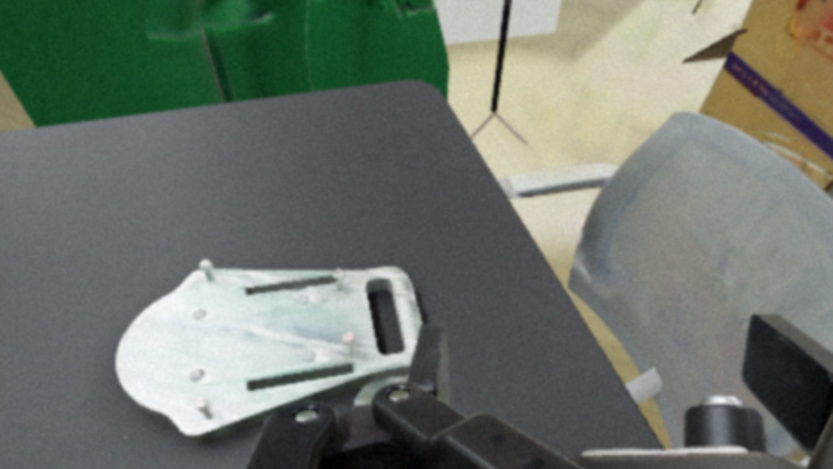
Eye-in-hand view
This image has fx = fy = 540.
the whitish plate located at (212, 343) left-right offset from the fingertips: left 11.1 inches
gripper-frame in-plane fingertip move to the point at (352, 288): left 6.3 inches and down 4.7 inches
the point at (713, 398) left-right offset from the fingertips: right 3.3 inches
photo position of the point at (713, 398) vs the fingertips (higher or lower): lower
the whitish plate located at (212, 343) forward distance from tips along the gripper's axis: 11.8 inches
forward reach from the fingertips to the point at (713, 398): 3.0 inches
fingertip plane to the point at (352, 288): 14.7 inches
